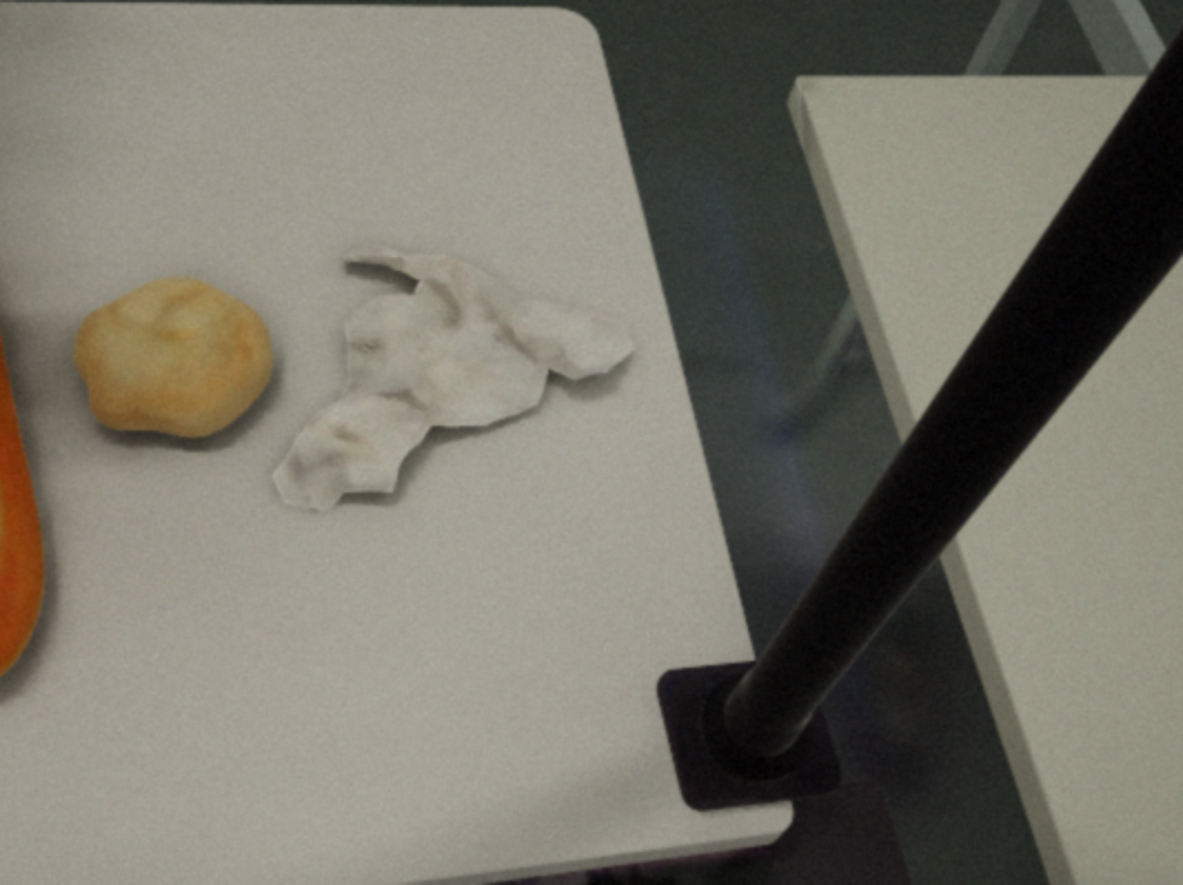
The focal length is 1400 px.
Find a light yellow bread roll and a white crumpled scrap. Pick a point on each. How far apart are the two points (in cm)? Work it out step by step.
Light yellow bread roll: pixel (149, 344), depth ≈ 74.2 cm
White crumpled scrap: pixel (482, 353), depth ≈ 80.9 cm
Difference in the image plane ≈ 17.2 cm
Depth difference = 80.9 − 74.2 = 6.7 cm
Distance = √(difference in the image plane² + depth difference²) = √(17.2² + 6.7²) = 18.5 cm
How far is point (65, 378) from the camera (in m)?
0.771
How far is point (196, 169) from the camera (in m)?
0.865
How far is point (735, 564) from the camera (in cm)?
165.2
